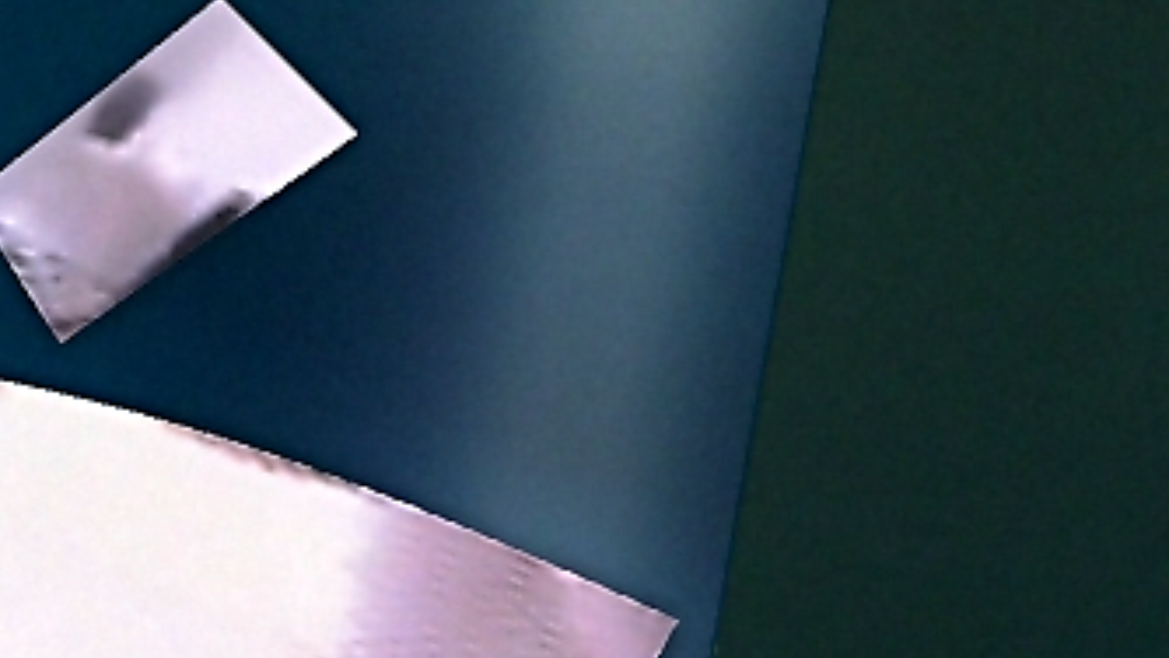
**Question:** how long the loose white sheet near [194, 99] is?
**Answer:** 14.2 cm

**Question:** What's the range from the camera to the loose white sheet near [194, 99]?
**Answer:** 94.8 cm

